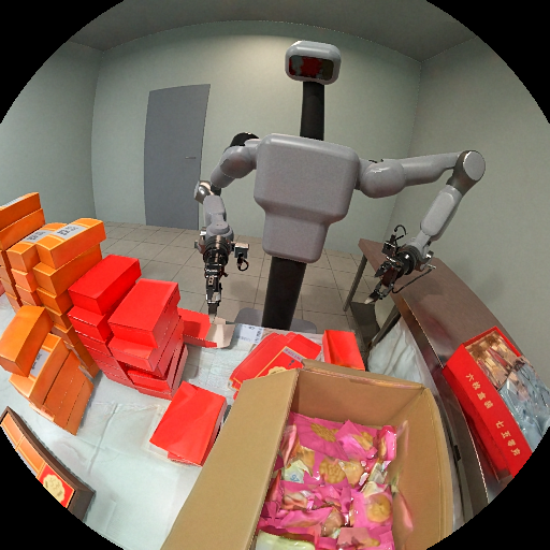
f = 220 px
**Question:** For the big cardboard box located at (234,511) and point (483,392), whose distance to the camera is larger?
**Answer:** Point (483,392).

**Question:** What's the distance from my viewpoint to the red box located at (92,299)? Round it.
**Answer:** ~29 cm.

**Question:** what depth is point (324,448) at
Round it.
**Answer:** ~30 cm.

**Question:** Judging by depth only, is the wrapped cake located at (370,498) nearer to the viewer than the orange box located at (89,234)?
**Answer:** Yes.

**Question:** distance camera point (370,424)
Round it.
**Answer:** ~41 cm.

